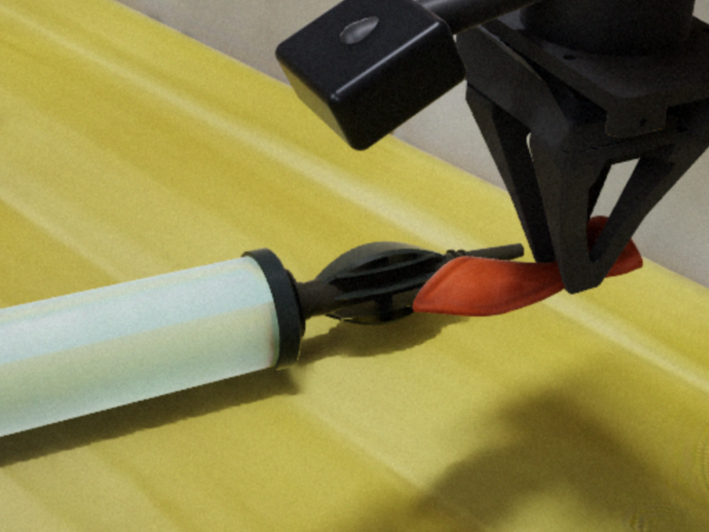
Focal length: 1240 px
The 3D distance between the surface at 491,26 and the surface at 599,353 comes to 208 mm.
Along the camera's viewing axis, the surface at 599,353 is 561 mm out.
The 3D distance between the surface at 473,445 and the surface at 592,400 comes to 63 mm.
From the camera's viewpoint, the farther of the surface at 592,400 and the surface at 491,26 is the surface at 592,400.
The surface at 333,437 appears at a camera distance of 507 mm.
Looking through the camera, the surface at 507,348 is about 561 mm away.
